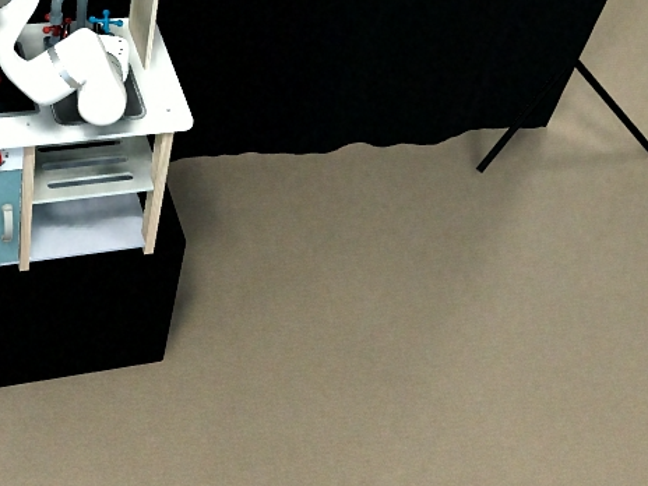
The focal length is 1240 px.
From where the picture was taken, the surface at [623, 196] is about 11 feet away.
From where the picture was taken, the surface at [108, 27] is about 7 feet away.
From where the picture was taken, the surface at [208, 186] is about 10 feet away.
